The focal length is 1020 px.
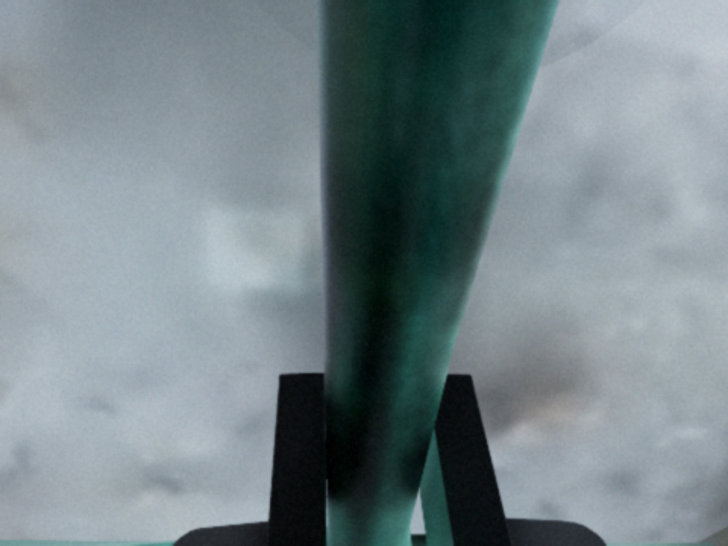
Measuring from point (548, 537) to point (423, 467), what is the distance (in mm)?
27

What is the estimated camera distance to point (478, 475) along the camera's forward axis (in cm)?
12.9

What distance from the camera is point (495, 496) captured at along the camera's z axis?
0.125 meters

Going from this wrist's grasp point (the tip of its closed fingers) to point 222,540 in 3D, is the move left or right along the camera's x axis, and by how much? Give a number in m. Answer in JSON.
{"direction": "left", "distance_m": 0.019}

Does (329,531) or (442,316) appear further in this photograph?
(329,531)

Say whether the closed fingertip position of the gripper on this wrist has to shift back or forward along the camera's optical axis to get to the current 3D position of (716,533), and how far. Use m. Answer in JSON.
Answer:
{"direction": "forward", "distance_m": 0.125}

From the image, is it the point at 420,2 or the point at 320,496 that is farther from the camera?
the point at 320,496

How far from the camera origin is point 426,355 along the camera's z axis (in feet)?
0.370

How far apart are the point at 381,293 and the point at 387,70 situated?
0.030 m

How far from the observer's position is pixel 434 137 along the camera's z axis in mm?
81

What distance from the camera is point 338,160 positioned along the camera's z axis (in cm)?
8.8

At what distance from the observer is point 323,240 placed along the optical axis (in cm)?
10.3

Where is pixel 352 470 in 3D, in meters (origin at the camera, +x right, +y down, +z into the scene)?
(-0.002, 0.027, 0.138)

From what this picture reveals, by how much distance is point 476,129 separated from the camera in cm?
8.2

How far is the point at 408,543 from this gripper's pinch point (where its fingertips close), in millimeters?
31

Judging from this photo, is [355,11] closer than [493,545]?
Yes

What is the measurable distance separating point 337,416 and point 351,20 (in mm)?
65

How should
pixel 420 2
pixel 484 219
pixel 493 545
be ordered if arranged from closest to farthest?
1. pixel 420 2
2. pixel 484 219
3. pixel 493 545

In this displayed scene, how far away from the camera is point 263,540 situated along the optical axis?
0.123m

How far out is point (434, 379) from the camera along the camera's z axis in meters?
0.119

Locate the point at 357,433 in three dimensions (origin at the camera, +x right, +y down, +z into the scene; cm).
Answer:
(-0.1, 2.0, 12.8)

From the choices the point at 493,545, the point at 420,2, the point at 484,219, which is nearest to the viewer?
the point at 420,2

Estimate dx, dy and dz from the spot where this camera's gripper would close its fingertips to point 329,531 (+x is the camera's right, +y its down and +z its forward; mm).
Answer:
(-7, 19, 14)

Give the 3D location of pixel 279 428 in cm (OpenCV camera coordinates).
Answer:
(-1.1, 2.1, 13.7)

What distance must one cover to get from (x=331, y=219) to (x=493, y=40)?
2.8 centimetres

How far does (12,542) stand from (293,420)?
4.17 inches
